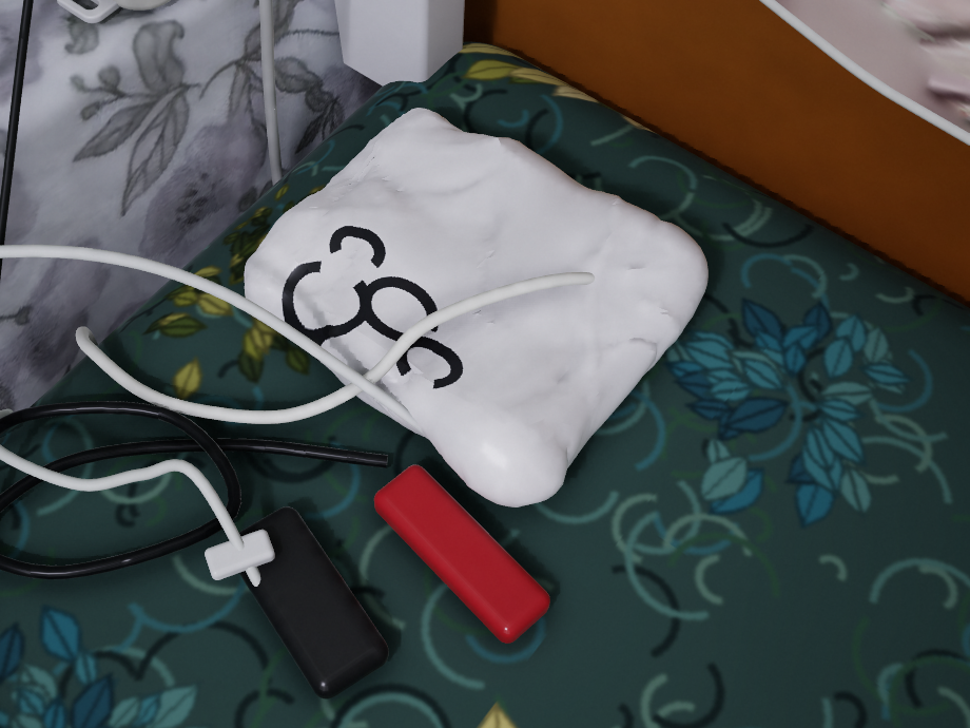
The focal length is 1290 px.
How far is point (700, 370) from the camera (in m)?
0.491
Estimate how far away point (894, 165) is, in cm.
51.8
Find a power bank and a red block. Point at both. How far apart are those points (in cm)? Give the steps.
Power bank: pixel (291, 579), depth: about 43.1 cm
Red block: pixel (482, 567), depth: about 43.5 cm
Offset across the image: about 6.4 cm
Depth offset = 43.5 - 43.1 = 0.4 cm
Straight-line distance = sqrt(offset across the image^2 + depth offset^2) = sqrt(6.4^2 + 0.4^2) = 6.4 cm
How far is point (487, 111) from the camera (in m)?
0.561
